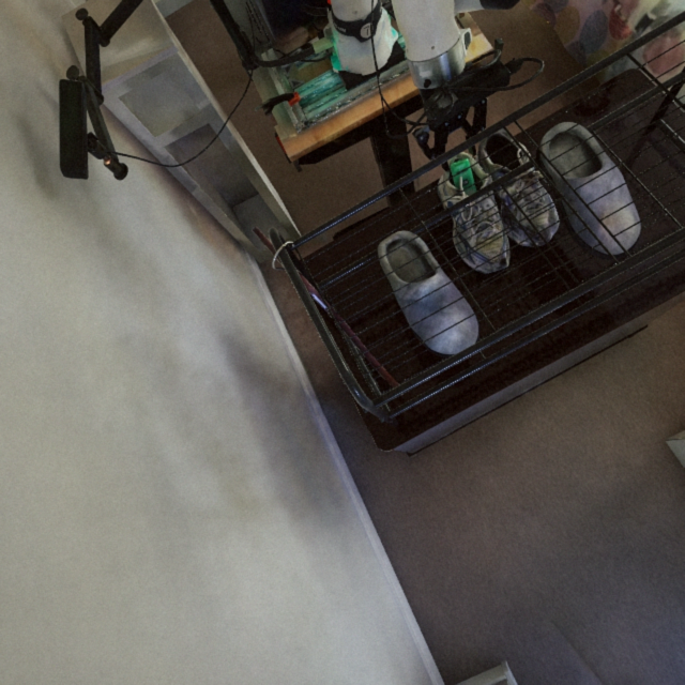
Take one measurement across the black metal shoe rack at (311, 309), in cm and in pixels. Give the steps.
Actual size ≈ 34.5 cm
Opposite edges: (477, 133), (583, 313)
Apparent size = sqrt((583 - 477)^2 + (313 - 133)^2) = 209 px
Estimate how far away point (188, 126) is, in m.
1.243
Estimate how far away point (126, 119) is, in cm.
115.5
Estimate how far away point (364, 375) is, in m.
0.631
